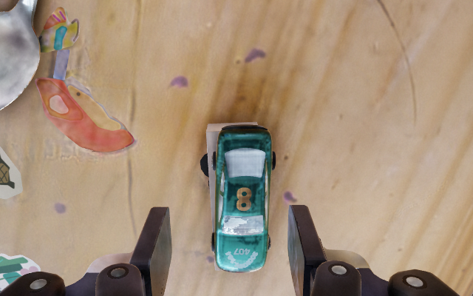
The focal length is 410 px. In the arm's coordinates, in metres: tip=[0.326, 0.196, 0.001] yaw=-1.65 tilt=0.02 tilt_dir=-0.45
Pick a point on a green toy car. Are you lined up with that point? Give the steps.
Green toy car: pixel (237, 151)
Spot straight below the gripper: (231, 203)
Offset right in the image ≈ 0.003 m
Offset up in the image ≈ 0.022 m
Image right, in the arm's axes = (cos(yaw), sin(yaw)) = (cos(-1.65), sin(-1.65)) = (-0.079, -0.997)
Image up, in the arm's axes = (-sin(yaw), cos(yaw)) = (0.997, -0.079)
Move = offset right * image right + offset up * image up = 0.003 * (-0.079, -0.997) + 0.022 * (0.997, -0.079) = (0.022, -0.005) m
New position = tip + move = (0.326, 0.196) + (0.022, -0.005) = (0.348, 0.191) m
Length of the move = sqrt(0.022^2 + (-0.005)^2) = 0.023 m
Lined up (within 0.02 m)? 0.023 >= 0.02, so no
